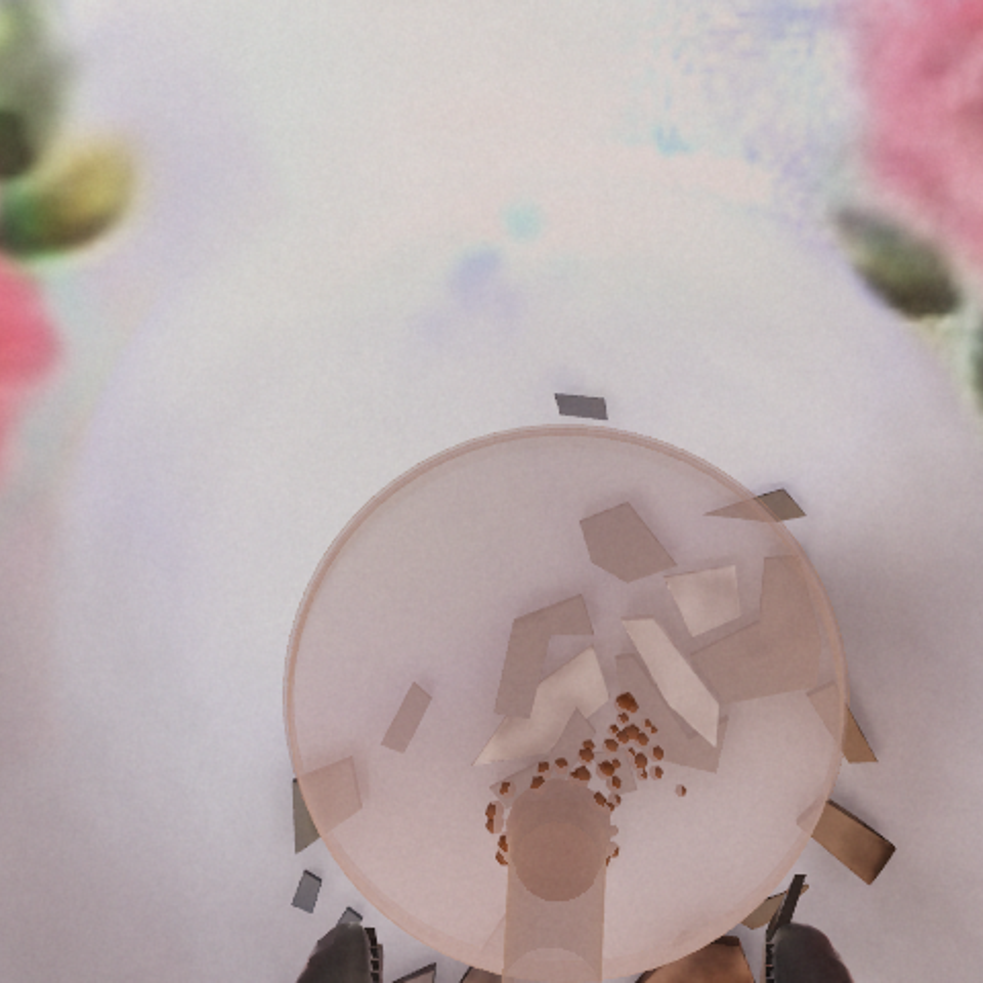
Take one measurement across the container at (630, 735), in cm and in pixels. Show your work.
Real size ~ 7.1 cm
Edges: (311, 575), (814, 827)
Size in the image = sqrt((814 - 311)**2 + (827 - 575)**2) = 563 px
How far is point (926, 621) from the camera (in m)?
0.19
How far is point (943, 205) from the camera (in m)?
0.17
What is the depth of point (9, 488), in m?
0.18
